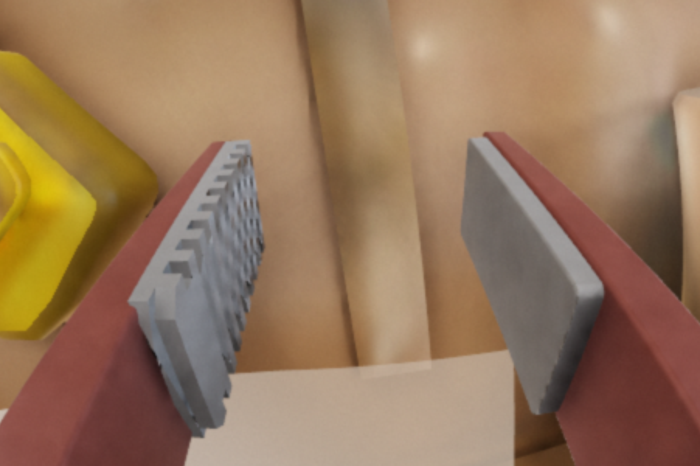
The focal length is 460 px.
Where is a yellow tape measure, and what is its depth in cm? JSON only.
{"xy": [10, 205], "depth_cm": 7.4}
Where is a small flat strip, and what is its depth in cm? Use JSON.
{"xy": [385, 170], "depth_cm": 9.8}
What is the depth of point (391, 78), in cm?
9.3
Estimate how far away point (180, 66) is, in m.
0.09
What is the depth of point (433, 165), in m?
0.10
